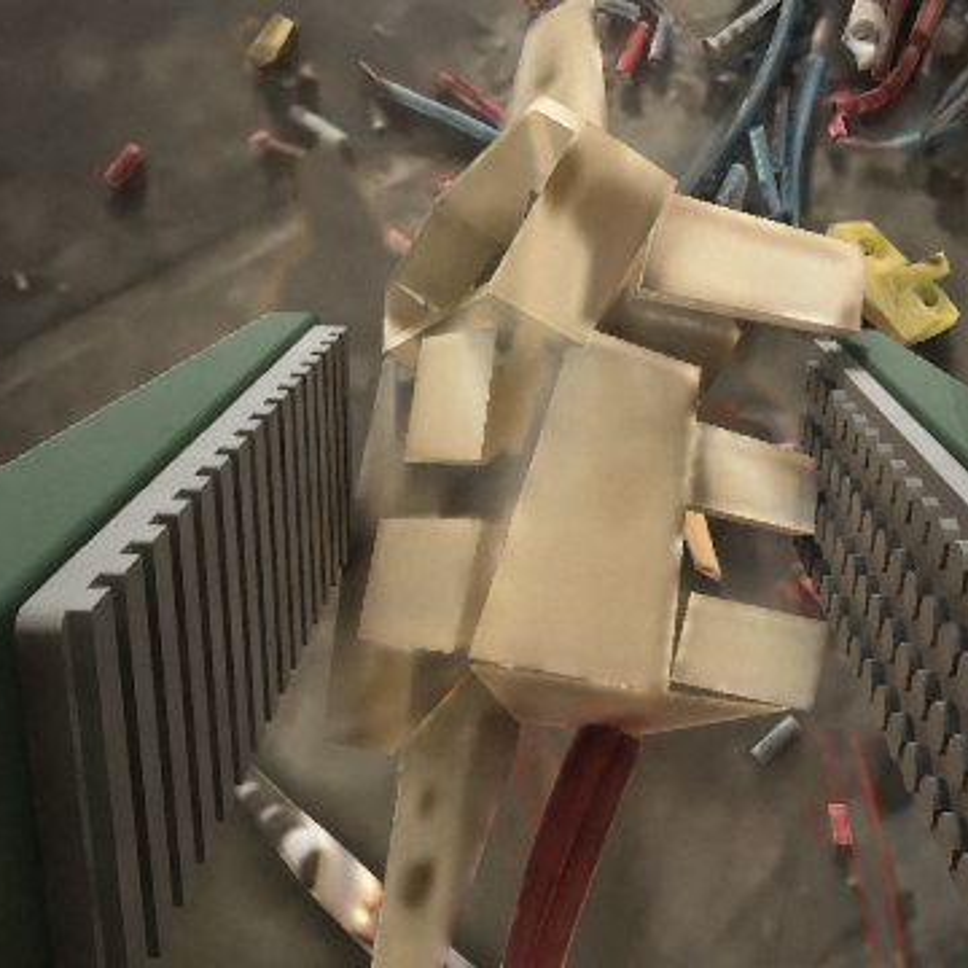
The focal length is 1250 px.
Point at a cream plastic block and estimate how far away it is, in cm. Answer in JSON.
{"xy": [549, 262], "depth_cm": 9.8}
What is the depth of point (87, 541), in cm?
6.2
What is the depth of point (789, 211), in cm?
27.4
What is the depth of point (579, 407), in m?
0.101
